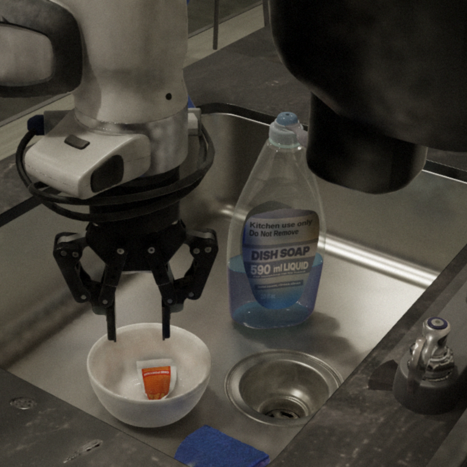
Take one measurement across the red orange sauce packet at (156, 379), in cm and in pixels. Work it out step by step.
Real span ≈ 3.6 cm
Edge pixels: (139, 381), (176, 377)
Apparent span = √((176 - 139)² + (381 - 377)²) = 37 px
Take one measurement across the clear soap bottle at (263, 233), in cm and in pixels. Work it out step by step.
Real span ≈ 10.3 cm
Edge pixels: (228, 229), (325, 240)
Apparent span = √((325 - 228)² + (240 - 229)²) = 98 px
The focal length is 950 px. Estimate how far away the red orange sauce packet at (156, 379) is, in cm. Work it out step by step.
Depth = focal length × real span / apparent span = 950 × 3.6 / 37 = 92.4 cm
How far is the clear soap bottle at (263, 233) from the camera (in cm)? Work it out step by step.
Depth = focal length × real span / apparent span = 950 × 10.3 / 98 = 99.8 cm
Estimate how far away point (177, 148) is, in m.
0.73
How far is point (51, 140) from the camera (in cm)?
71.8
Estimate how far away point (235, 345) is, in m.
1.00
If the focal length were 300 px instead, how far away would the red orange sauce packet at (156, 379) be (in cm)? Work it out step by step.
Depth = focal length × real span / apparent span = 300 × 3.6 / 37 = 29.2 cm
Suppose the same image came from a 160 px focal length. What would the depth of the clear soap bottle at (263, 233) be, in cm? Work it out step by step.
Depth = focal length × real span / apparent span = 160 × 10.3 / 98 = 16.8 cm
